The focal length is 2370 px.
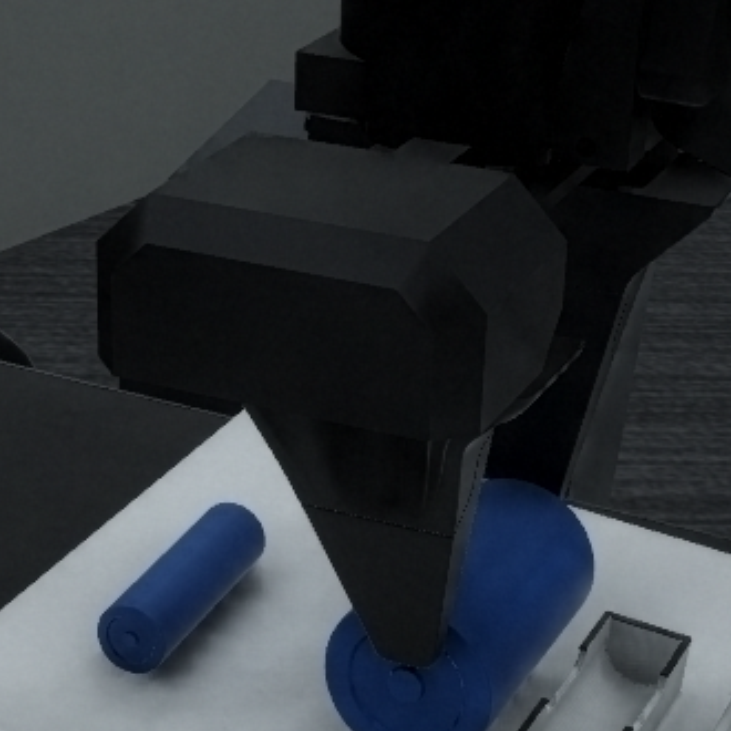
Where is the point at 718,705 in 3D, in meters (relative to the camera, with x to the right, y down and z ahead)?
(0.071, 0.068, 0.474)

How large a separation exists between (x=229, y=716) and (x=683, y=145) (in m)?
0.15

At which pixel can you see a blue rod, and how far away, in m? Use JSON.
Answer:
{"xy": [224, 557], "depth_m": 0.479}

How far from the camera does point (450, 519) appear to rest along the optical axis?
0.39 metres

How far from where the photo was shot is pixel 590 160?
37.9 cm

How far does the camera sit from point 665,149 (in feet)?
1.51

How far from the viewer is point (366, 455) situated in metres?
0.40

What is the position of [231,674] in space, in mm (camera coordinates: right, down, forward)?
(-26, 61, 463)

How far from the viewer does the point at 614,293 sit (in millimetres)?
453

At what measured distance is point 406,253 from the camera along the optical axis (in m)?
0.33

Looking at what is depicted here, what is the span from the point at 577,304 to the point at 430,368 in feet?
0.43

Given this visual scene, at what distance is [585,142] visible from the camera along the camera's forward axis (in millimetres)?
383

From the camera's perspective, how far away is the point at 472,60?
0.38 metres
